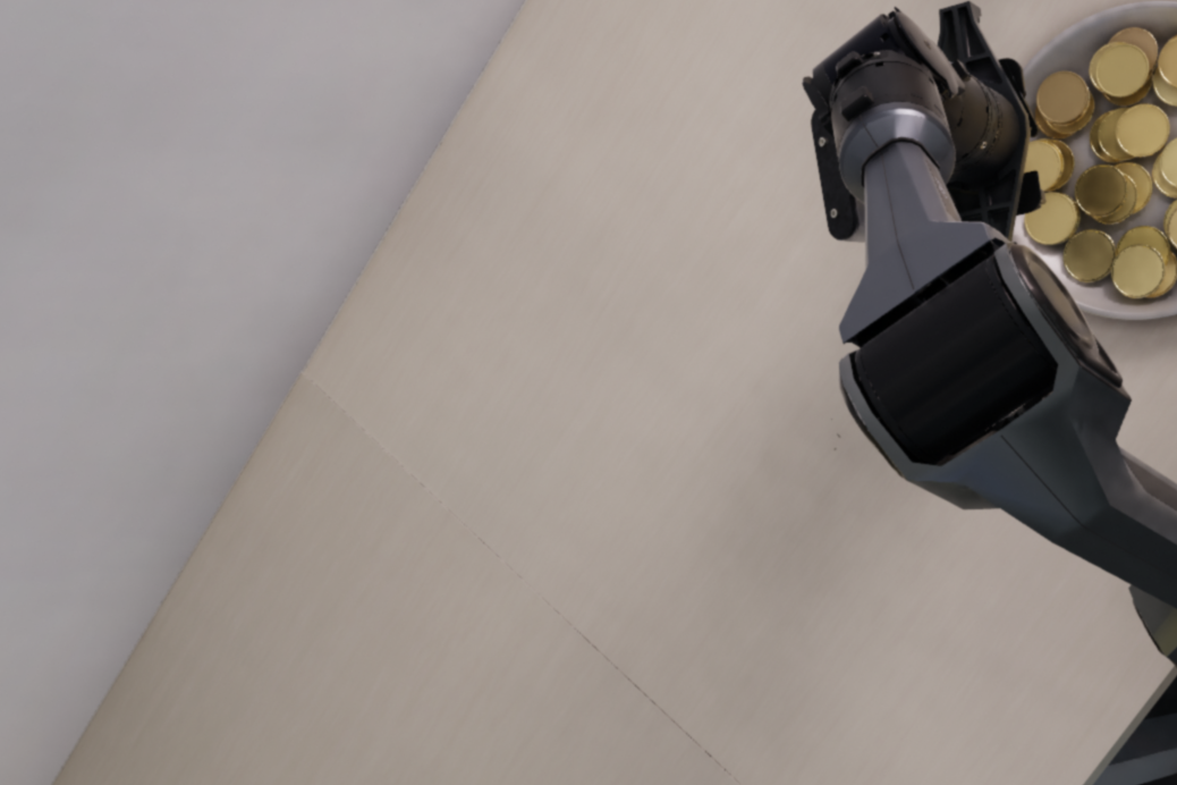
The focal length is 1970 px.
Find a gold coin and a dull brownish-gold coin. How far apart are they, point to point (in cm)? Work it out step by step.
Gold coin: at (1117, 69), depth ≈ 123.9 cm
Dull brownish-gold coin: at (1060, 94), depth ≈ 126.1 cm
Difference in the image plane ≈ 3.3 cm
Depth difference = 126.1 - 123.9 = 2.2 cm
Distance = √(difference in the image plane² + depth difference²) = √(3.3² + 2.2²) = 4.0 cm
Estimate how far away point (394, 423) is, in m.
1.519
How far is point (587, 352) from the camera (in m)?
1.435
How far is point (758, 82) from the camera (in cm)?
138.6
